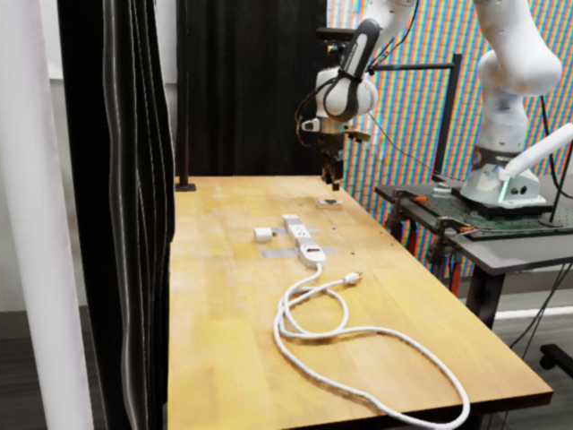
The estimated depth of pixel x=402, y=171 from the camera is 204.9cm.
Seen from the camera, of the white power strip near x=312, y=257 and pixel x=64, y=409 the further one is the white power strip near x=312, y=257.
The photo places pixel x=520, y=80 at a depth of 106.5cm.
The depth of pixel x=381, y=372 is 75.9cm.
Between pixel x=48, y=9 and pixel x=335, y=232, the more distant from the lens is pixel x=48, y=9.
